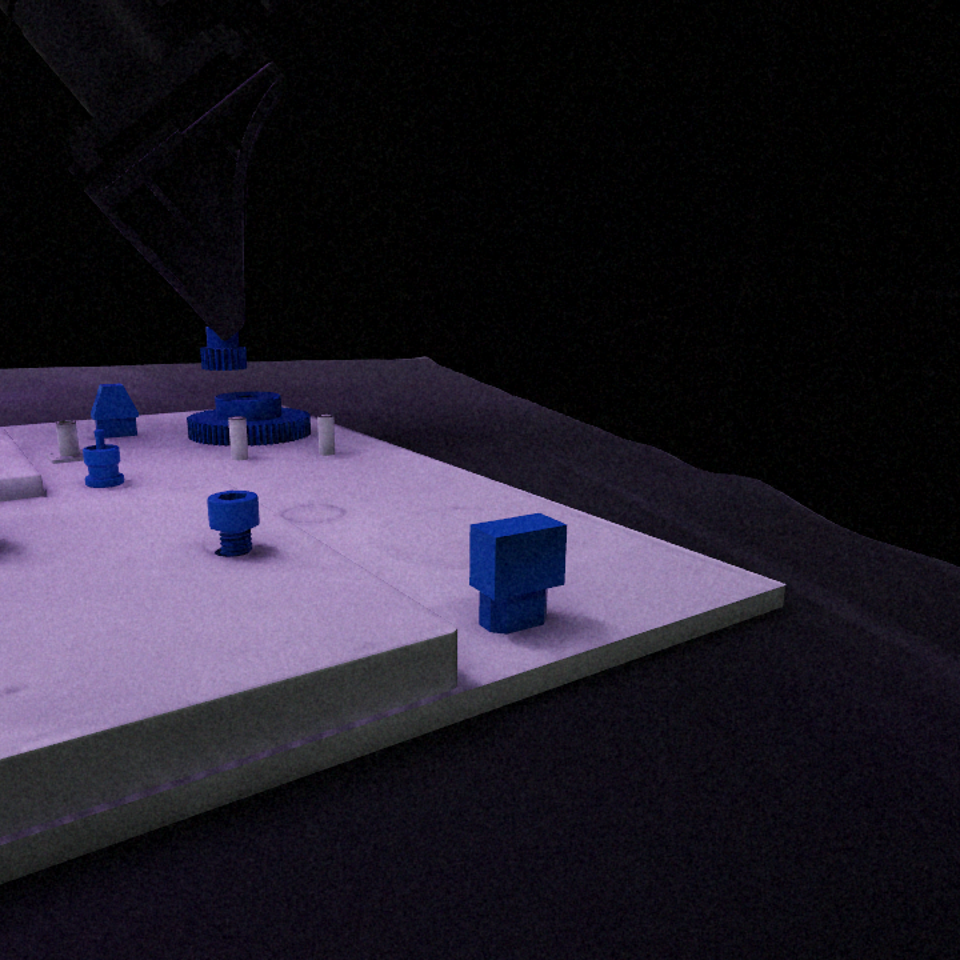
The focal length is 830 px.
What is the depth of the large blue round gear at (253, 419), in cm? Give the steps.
True span ≈ 6.2 cm
Edge pixels: (186, 419), (310, 419)
Apparent span = 310 - 186 = 124 px
Distance = focal length · true span / apparent span = 830 · 6.2 / 124 = 41.5 cm
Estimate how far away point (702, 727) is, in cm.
17.7
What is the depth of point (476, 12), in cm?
105.2
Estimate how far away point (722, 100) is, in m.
0.990
